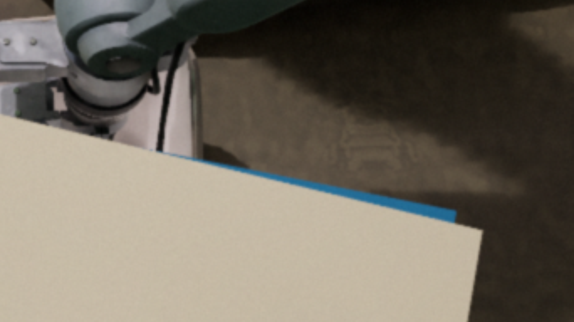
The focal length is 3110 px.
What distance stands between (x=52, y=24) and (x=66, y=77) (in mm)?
55

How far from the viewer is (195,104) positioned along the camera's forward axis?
2.45 metres

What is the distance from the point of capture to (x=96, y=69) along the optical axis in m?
2.29

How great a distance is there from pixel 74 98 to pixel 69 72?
0.04 meters

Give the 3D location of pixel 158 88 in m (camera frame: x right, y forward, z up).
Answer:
(-0.098, 2.383, 0.056)

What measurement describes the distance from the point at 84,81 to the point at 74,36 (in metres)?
0.07

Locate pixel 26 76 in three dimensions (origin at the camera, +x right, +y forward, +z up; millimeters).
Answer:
(-197, 2347, 64)

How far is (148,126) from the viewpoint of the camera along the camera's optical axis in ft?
8.66

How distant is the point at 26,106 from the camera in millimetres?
2432

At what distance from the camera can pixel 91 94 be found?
2370 millimetres

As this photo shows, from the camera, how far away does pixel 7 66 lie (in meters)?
2.34

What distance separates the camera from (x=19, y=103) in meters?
2.44

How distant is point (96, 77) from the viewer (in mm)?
2330

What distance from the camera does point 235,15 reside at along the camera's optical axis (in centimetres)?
222.6

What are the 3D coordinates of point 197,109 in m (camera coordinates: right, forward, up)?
(-0.071, 2.459, 0.040)

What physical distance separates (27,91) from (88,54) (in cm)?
17.6

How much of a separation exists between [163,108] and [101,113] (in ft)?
0.32
